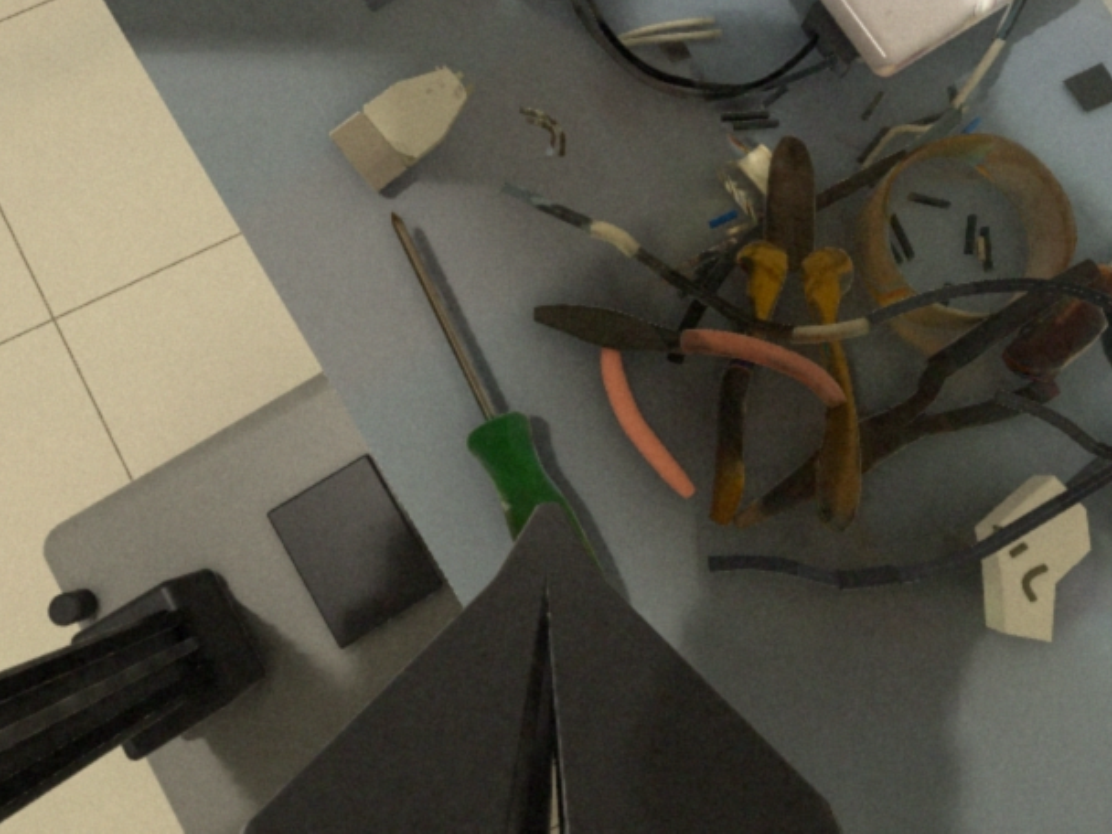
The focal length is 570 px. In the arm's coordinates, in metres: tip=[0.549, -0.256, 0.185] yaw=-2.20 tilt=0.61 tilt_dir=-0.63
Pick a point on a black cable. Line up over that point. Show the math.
Black cable: at (988, 286)
Where the gripper would land: (554, 493)
Gap right in the picture ≈ 0.158 m
Gap up in the picture ≈ 0.070 m
Picture right, in the arm's axes = (cos(yaw), sin(yaw)) = (cos(-2.20), sin(-2.20)) = (-0.589, -0.808)
Picture up, in the arm's axes = (-sin(yaw), cos(yaw)) = (0.808, -0.589)
Move = gap right × picture right + gap up × picture up = 0.158 × (-0.589, -0.808) + 0.070 × (0.808, -0.589) = (-0.037, -0.169) m
Goal = tip + move = (0.549, -0.256) + (-0.037, -0.169) = (0.512, -0.425) m
Length of the move = √((-0.037)² + (-0.169)²) = 0.173 m
Lined up to begin with (within 0.02 m)? 0.173 ≥ 0.02, so no
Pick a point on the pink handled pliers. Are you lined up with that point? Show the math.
Pink handled pliers: at (615, 339)
Where the gripper would land: (554, 493)
Gap right in the picture ≈ 0.027 m
Gap up in the picture ≈ 0.062 m
Picture right, in the arm's axes = (cos(yaw), sin(yaw)) = (cos(-2.20), sin(-2.20)) = (-0.589, -0.808)
Picture up, in the arm's axes = (-sin(yaw), cos(yaw)) = (0.808, -0.589)
Move = gap right × picture right + gap up × picture up = 0.027 × (-0.589, -0.808) + 0.062 × (0.808, -0.589) = (0.034, -0.058) m
Goal = tip + move = (0.549, -0.256) + (0.034, -0.058) = (0.583, -0.314) m
Length of the move = √(0.034² + (-0.058)²) = 0.067 m
Lined up (within 0.02 m)? 0.067 ≥ 0.02, so no
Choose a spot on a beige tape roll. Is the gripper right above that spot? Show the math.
Beige tape roll: at (1043, 229)
Where the gripper would land: (554, 493)
Gap right in the picture ≈ 0.216 m
Gap up in the picture ≈ 0.106 m
Picture right, in the arm's axes = (cos(yaw), sin(yaw)) = (cos(-2.20), sin(-2.20)) = (-0.589, -0.808)
Picture up, in the arm's axes = (-sin(yaw), cos(yaw)) = (0.808, -0.589)
Move = gap right × picture right + gap up × picture up = 0.216 × (-0.589, -0.808) + 0.106 × (0.808, -0.589) = (-0.042, -0.237) m
Goal = tip + move = (0.549, -0.256) + (-0.042, -0.237) = (0.507, -0.493) m
Length of the move = √((-0.042)² + (-0.237)²) = 0.241 m
Lined up (within 0.02 m)? 0.241 ≥ 0.02, so no
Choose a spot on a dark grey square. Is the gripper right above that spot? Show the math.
Dark grey square: at (1101, 85)
Where the gripper would land: (554, 493)
Gap right in the picture ≈ 0.257 m
Gap up in the picture ≈ 0.177 m
Picture right, in the arm's axes = (cos(yaw), sin(yaw)) = (cos(-2.20), sin(-2.20)) = (-0.589, -0.808)
Picture up, in the arm's axes = (-sin(yaw), cos(yaw)) = (0.808, -0.589)
Move = gap right × picture right + gap up × picture up = 0.257 × (-0.589, -0.808) + 0.177 × (0.808, -0.589) = (-0.008, -0.312) m
Goal = tip + move = (0.549, -0.256) + (-0.008, -0.312) = (0.541, -0.568) m
Length of the move = √((-0.008)² + (-0.312)²) = 0.312 m
Lined up (within 0.02 m)? 0.312 ≥ 0.02, so no
